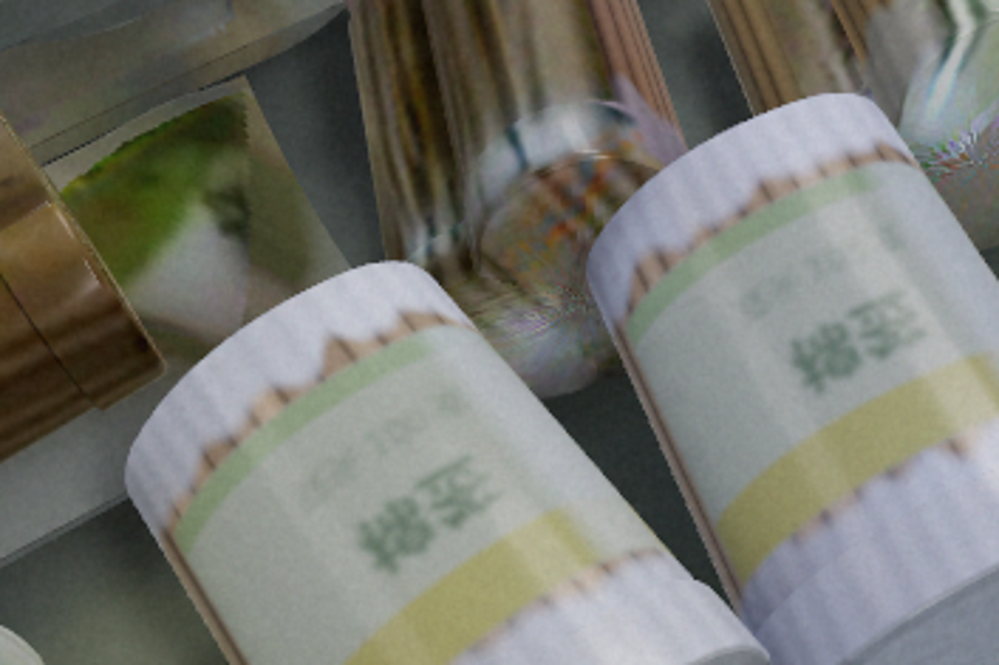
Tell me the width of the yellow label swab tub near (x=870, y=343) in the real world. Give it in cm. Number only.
4.6
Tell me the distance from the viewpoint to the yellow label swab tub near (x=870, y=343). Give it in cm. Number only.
19.2
